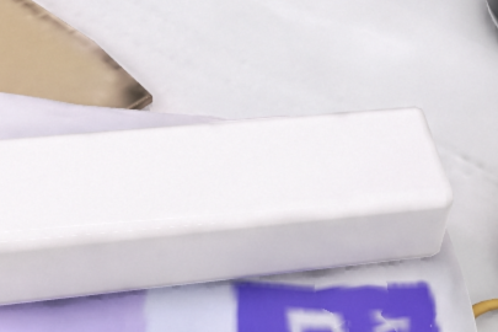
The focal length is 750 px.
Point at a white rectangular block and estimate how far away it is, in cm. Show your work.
Pixel: (322, 215)
Endpoints: (162, 126), (175, 285)
Apparent span = √((175 − 162)² + (285 − 126)²) = 160 px
True span ≈ 3.0 cm
Distance from the camera = focal length × true span ÷ apparent span = 750 × 3.0 ÷ 160 = 14.1 cm
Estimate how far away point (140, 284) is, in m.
0.142
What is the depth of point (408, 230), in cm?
14.4
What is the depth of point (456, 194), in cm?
25.3
